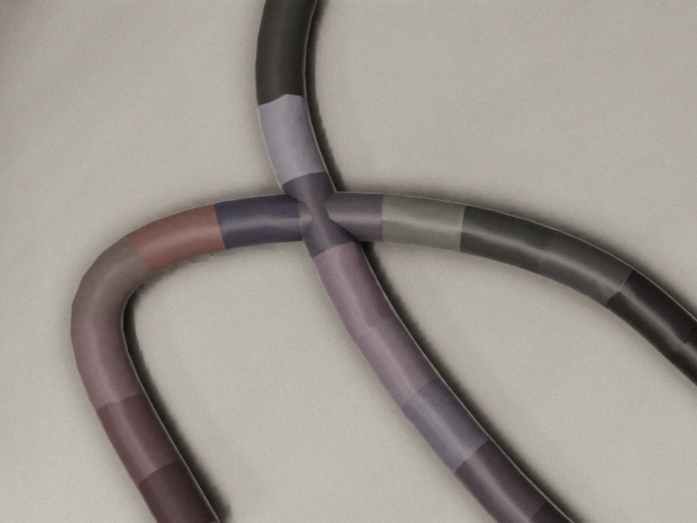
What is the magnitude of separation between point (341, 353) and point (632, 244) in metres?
0.057

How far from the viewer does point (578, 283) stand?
44.4 cm

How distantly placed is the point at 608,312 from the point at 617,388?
14mm

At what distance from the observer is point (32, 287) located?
0.460m

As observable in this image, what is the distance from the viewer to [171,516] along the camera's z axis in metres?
0.438

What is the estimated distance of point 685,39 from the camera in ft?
1.508

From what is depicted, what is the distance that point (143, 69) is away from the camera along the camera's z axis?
46.7cm

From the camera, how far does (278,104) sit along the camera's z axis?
1.489 ft

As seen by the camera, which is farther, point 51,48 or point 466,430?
point 51,48

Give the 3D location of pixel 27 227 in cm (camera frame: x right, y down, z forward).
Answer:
(-6.0, -0.6, 46.3)

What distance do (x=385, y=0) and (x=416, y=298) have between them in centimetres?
5.8

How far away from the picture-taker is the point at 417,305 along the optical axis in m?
0.453

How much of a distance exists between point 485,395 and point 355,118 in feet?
0.189

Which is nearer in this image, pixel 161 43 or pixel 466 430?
pixel 466 430

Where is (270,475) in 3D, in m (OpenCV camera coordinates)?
(-0.014, 0.039, 0.449)

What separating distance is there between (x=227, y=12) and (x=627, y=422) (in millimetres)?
108

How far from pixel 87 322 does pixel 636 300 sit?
0.099m

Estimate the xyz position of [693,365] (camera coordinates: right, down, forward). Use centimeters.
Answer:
(6.1, 1.8, 43.8)

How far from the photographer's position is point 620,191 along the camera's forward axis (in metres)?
0.454

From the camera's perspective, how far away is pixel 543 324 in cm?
45.0
